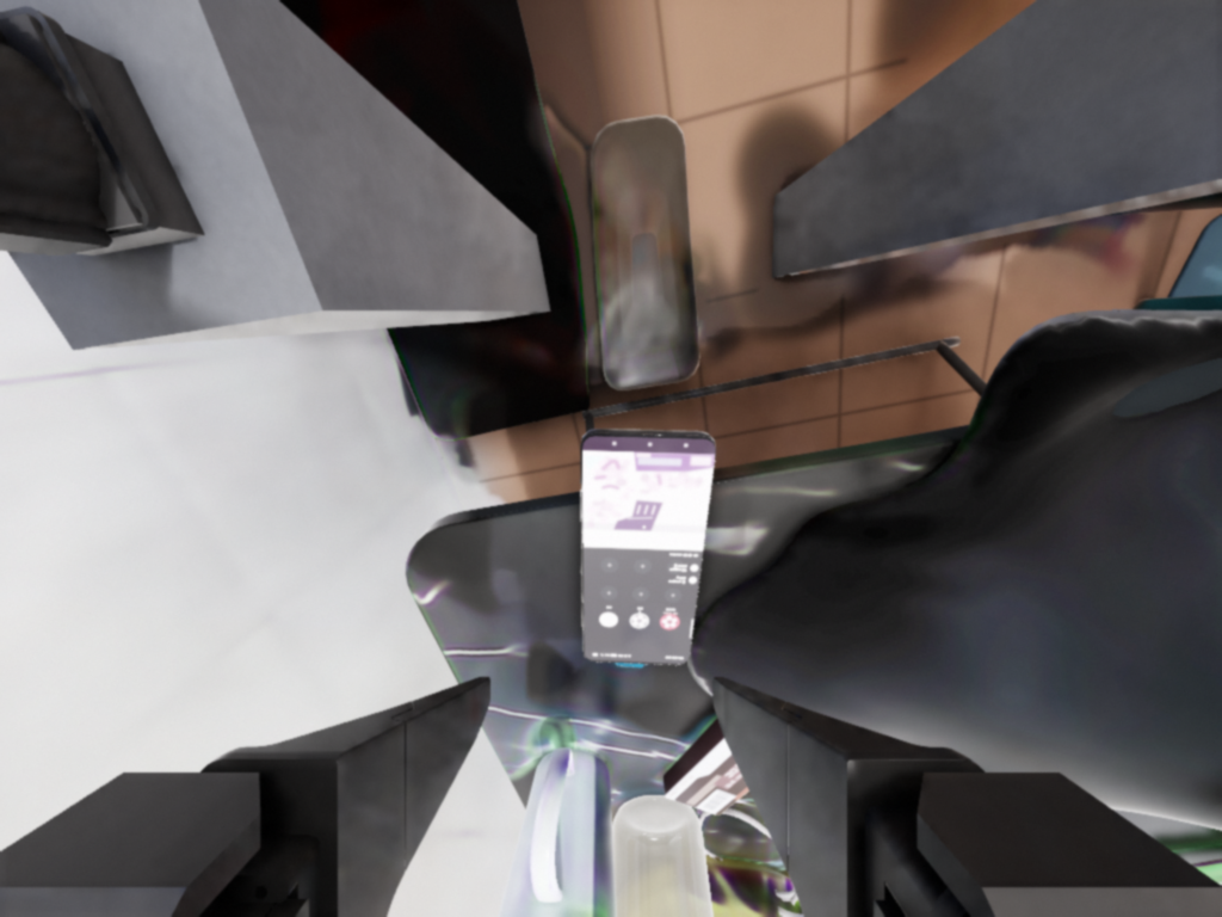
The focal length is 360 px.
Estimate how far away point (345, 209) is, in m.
0.203
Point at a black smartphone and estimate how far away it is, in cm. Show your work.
Position in the image: (628, 594)
Edge pixels: (581, 545), (704, 548)
Size in the image = √((704 - 581)² + (548 - 545)²) = 123 px
Actual size ≈ 7.2 cm
Distance from the camera = focal length × actual size / size in the image = 360 × 7.2 / 123 = 21.1 cm
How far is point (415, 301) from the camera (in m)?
0.262
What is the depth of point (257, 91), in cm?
15.8
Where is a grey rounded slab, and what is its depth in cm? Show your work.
Position in the image: (656, 328)
Edge pixels: (594, 255), (690, 249)
Size in the image = √((690 - 594)² + (255 - 249)²) = 96 px
Actual size ≈ 17.1 cm
Distance from the camera = focal length × actual size / size in the image = 360 × 17.1 / 96 = 64.1 cm
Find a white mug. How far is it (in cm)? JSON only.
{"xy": [543, 861], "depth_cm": 21.4}
